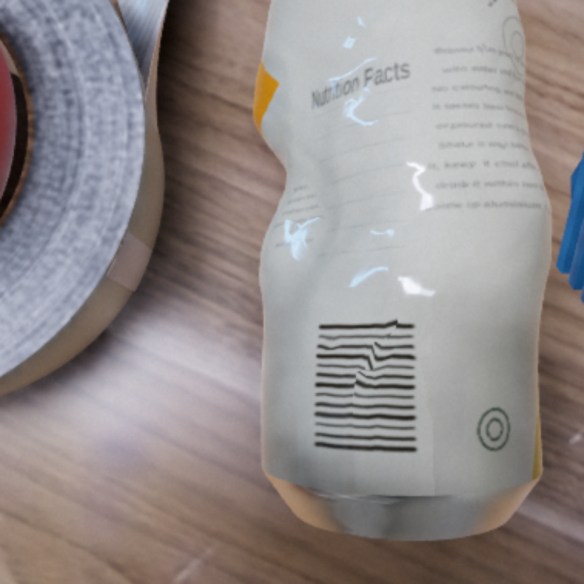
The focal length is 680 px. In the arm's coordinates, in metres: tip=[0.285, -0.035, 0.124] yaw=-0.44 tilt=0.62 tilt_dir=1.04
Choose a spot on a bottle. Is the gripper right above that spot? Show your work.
Bottle: at (432, 137)
Spot straight below the gripper: (242, 278)
Offset right in the picture ~ 0.036 m
Offset up in the picture ~ 0.022 m
Picture right, in the arm's axes = (cos(yaw), sin(yaw)) = (cos(-0.44), sin(-0.44)) = (0.905, -0.426)
Picture up, in the arm's axes = (-sin(yaw), cos(yaw)) = (0.426, 0.905)
Move = offset right * picture right + offset up * picture up = 0.036 * (0.905, -0.426) + 0.022 * (0.426, 0.905) = (0.042, 0.005) m
Goal = tip + move = (0.285, -0.035) + (0.042, 0.005) = (0.327, -0.030) m
Length of the move = sqrt(0.042**2 + 0.005**2) = 0.042 m
Lined up (within 0.02 m)? 0.042 >= 0.02, so no
